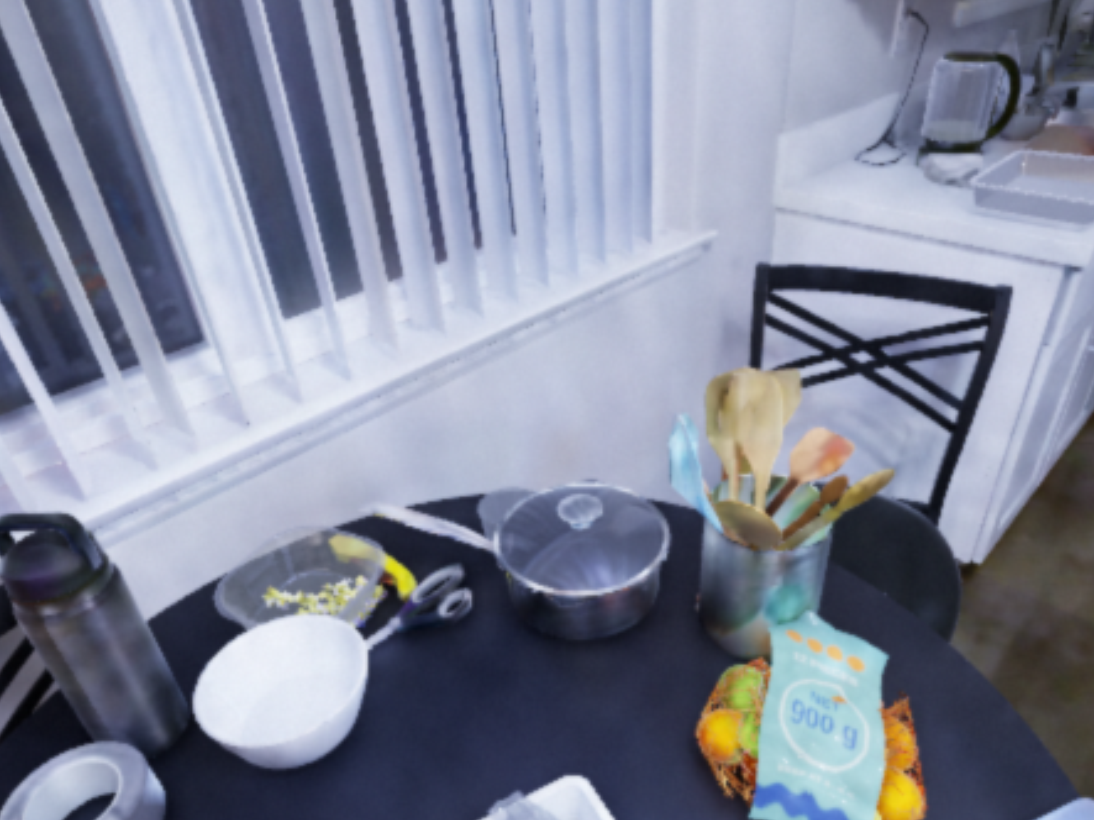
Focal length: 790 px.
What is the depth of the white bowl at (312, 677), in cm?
76.2
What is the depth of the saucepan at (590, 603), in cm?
90.3
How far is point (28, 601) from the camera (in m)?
0.659
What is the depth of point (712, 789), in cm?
73.3
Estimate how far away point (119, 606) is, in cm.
70.5
